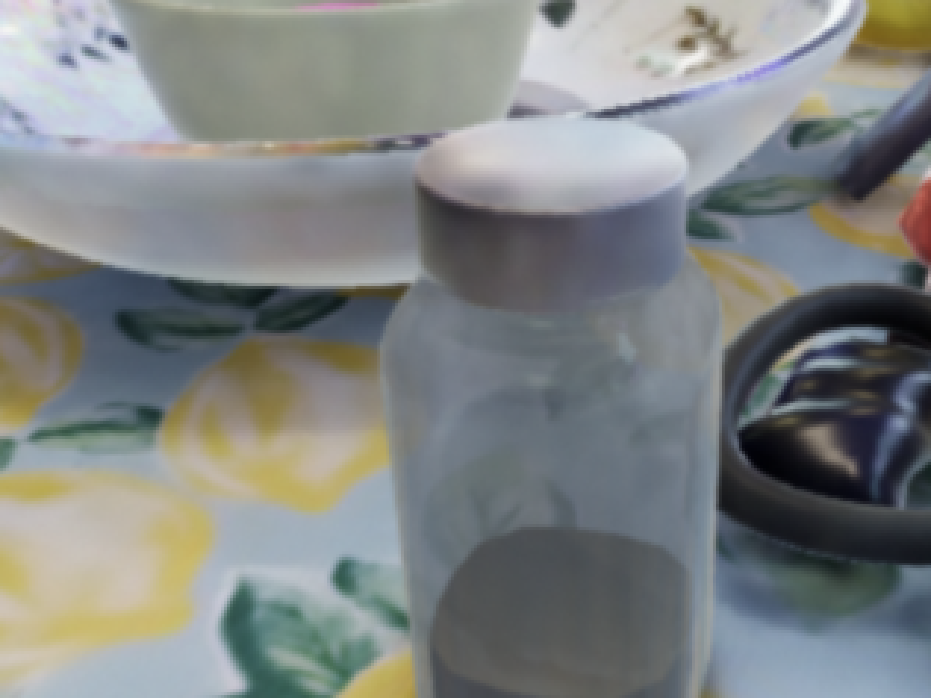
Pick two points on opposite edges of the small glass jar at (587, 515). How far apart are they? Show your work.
Physical size ~ 5.2 cm
Edges: (394, 515), (715, 515)
Size in pixels = 715 - 394 = 321 px
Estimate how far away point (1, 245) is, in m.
0.418
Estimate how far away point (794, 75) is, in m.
0.343
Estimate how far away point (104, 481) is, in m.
0.299
